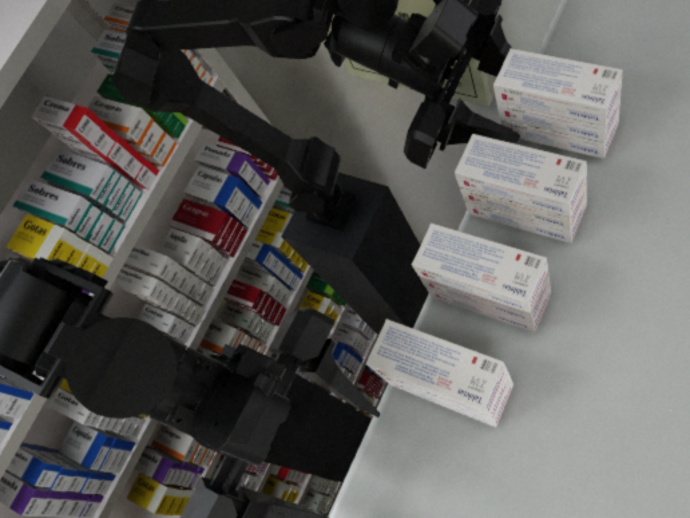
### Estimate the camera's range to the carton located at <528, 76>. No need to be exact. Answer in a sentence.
Looking through the camera, the carton located at <528, 76> is about 59 cm away.

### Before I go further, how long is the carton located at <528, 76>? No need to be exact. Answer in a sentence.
The estimated length of the carton located at <528, 76> is 11 cm.

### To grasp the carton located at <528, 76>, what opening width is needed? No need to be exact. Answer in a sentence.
In reality, the carton located at <528, 76> is 5 cm wide.

